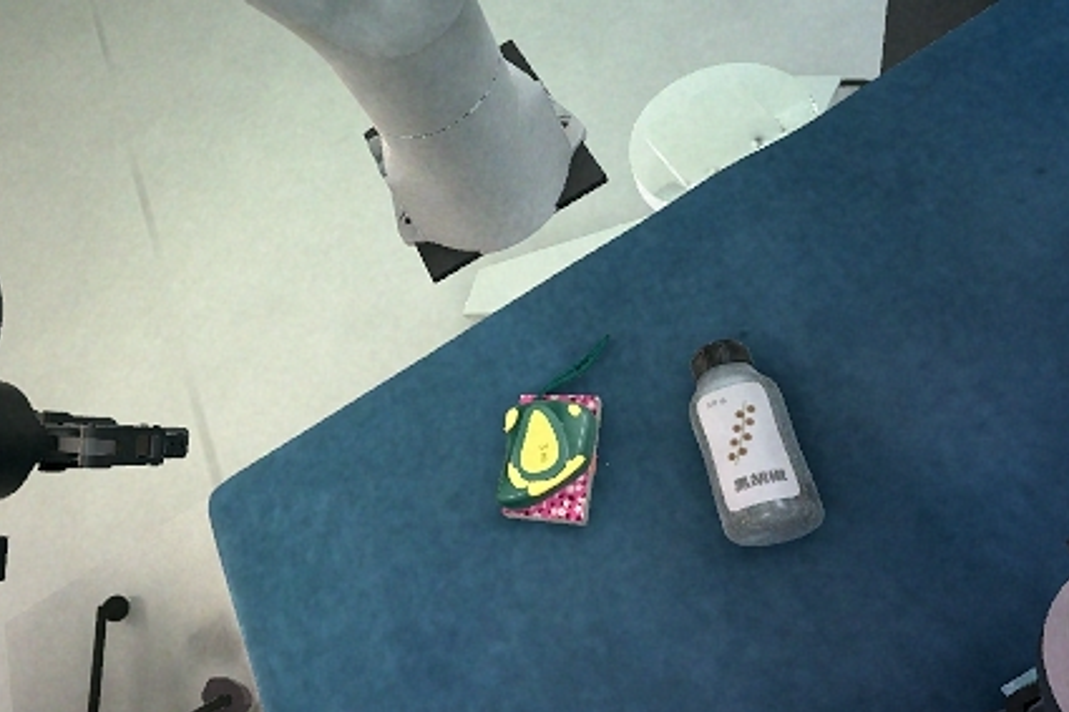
Before the grasp: does the grey bottle at (x=750, y=459) fit within a 0.1 metres grip aperture? (yes/no) Yes
What is the direct line distance between the grey bottle at (x=750, y=459) and the pink patterned box at (x=569, y=499) (m)? Tell me briefly. Estimated: 0.130 metres.
From this vantage point, how far off is the grey bottle at (x=750, y=459) (m)? Answer in a sentence. The depth is 0.487 metres.
How long is the grey bottle at (x=750, y=459), measured along its longest visible side (m)? Tell me briefly. Roughly 0.116 metres at its longest.
distance from camera to the pink patterned box at (x=569, y=499) (m)? Tell me briefly. About 0.566 metres.
